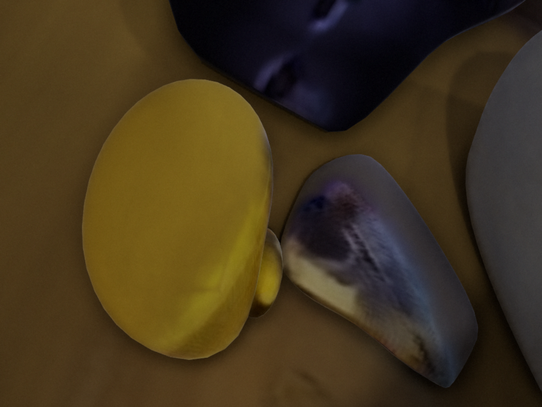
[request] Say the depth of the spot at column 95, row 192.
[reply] 23.6 cm
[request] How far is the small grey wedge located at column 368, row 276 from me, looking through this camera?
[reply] 25.2 cm
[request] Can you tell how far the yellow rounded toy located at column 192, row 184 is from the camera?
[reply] 22.8 cm
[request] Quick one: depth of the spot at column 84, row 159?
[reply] 29.5 cm
